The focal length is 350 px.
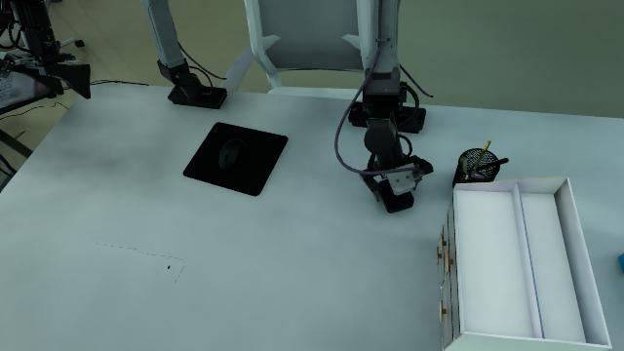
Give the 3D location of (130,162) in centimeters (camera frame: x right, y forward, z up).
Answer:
(-55.7, 106.1, 4.0)

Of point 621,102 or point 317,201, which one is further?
point 621,102

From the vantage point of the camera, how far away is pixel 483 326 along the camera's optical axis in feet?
1.544

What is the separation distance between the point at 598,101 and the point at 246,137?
175.3cm

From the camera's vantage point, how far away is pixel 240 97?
3.690ft

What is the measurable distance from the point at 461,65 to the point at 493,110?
1.241 meters

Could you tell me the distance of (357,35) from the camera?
3.923ft

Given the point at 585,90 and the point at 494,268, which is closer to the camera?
the point at 494,268

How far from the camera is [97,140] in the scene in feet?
3.746

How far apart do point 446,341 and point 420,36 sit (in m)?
2.029

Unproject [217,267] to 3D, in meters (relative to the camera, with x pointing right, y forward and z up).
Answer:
(-0.222, 0.820, -0.218)

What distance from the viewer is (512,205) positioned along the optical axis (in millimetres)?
552

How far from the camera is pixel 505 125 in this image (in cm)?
87.9

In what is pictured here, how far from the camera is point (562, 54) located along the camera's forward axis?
1.901 m

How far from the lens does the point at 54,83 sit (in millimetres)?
840

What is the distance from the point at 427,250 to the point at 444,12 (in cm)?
205.7

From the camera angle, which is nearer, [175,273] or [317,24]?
[175,273]
